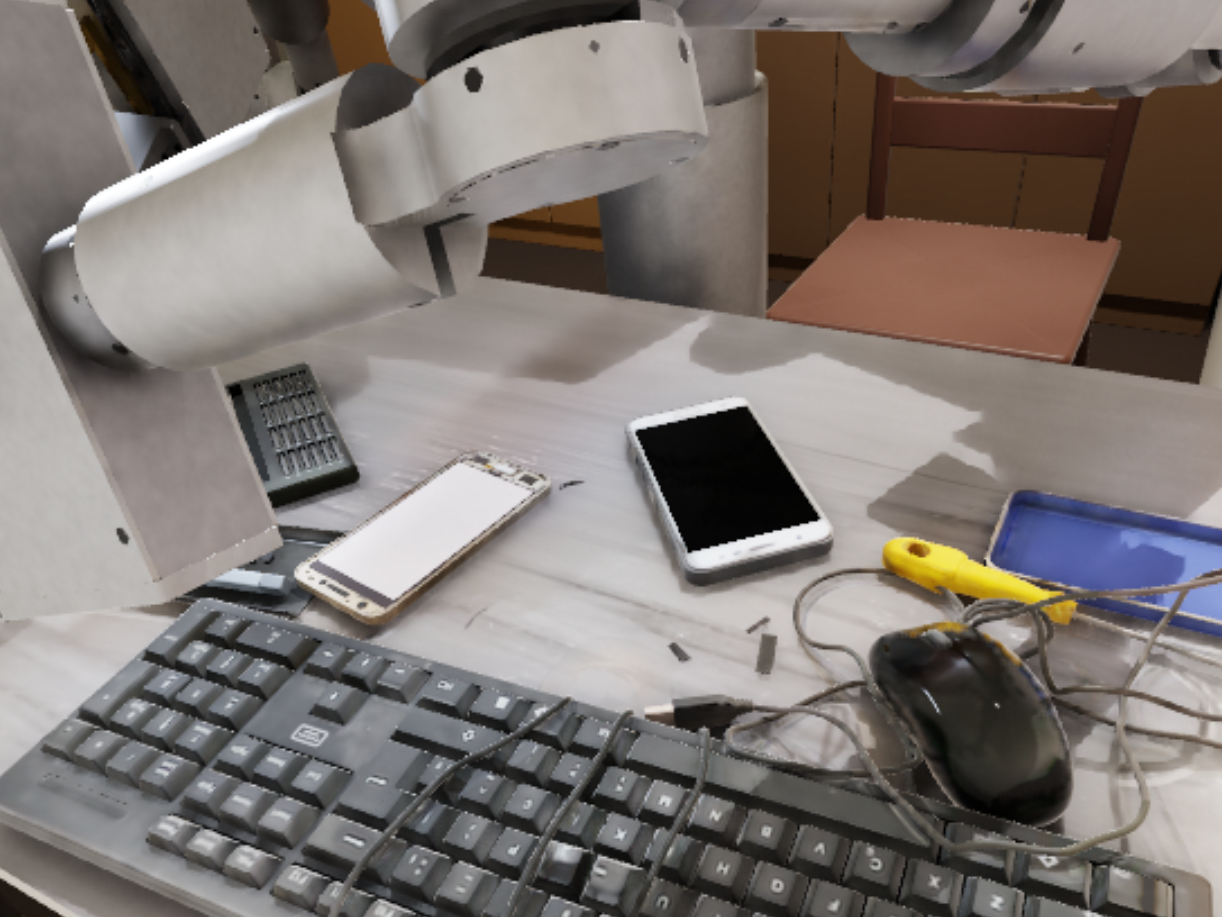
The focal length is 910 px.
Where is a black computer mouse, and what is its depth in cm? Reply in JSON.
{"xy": [935, 679], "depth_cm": 34.4}
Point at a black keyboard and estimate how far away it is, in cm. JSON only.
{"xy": [221, 760], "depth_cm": 35.8}
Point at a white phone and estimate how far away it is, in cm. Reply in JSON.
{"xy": [699, 450], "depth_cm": 51.8}
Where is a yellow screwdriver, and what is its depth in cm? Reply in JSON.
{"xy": [908, 563], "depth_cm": 42.9}
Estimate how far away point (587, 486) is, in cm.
52.2
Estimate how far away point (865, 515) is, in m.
0.479
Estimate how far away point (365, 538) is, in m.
0.488
